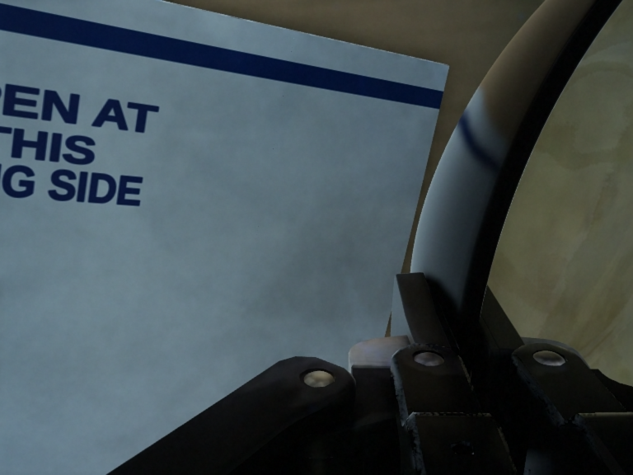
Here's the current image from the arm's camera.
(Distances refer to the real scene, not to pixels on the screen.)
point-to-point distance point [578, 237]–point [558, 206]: 1.7 centimetres.
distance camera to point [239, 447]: 9.8 centimetres.
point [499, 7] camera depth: 27.3 centimetres.
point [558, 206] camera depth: 22.2 centimetres.
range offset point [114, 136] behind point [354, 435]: 9.4 centimetres.
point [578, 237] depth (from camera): 23.3 centimetres.
